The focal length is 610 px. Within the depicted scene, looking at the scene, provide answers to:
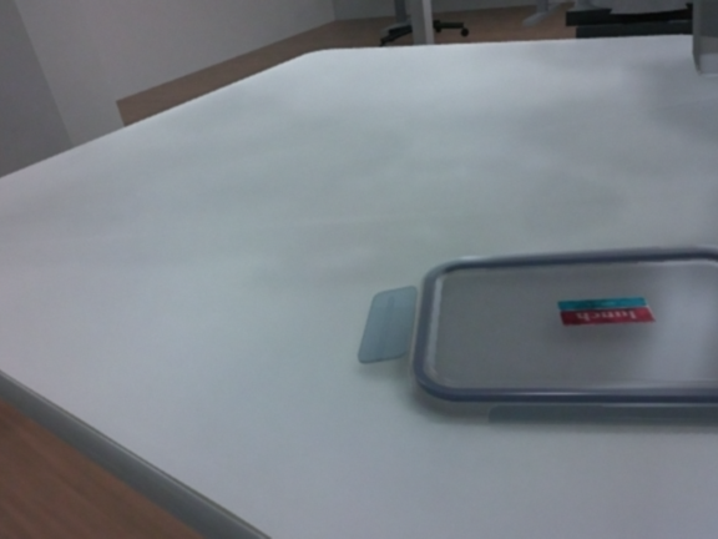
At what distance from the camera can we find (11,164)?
4.922 feet

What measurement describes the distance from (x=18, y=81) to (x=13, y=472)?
92.4cm

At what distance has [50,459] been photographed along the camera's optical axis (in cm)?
123.1

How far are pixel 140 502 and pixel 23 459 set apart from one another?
33.3 centimetres

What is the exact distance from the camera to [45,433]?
1.305 m

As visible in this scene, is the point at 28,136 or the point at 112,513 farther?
the point at 28,136

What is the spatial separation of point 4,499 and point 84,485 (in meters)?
0.159

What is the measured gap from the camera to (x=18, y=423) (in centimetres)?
134.9

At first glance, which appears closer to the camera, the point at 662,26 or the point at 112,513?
the point at 662,26

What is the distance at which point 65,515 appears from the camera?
1.097 m

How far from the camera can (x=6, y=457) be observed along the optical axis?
1.258m

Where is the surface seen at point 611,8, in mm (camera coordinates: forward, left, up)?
(664, -271, 281)

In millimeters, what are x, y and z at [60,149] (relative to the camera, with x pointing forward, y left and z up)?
(1592, 793, 319)

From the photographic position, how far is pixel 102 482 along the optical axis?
115.5 cm

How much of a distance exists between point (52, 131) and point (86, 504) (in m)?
0.964

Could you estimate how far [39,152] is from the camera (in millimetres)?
1550

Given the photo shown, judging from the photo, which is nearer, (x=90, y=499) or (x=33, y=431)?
(x=90, y=499)
